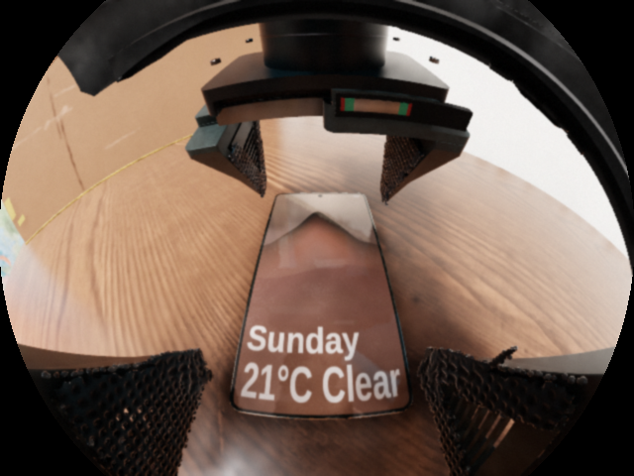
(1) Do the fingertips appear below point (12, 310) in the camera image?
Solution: yes
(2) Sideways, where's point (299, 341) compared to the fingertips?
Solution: 0.7 cm to the left
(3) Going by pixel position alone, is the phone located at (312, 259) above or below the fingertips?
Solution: above
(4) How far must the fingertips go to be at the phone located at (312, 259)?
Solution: about 6.7 cm
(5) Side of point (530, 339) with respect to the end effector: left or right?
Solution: right
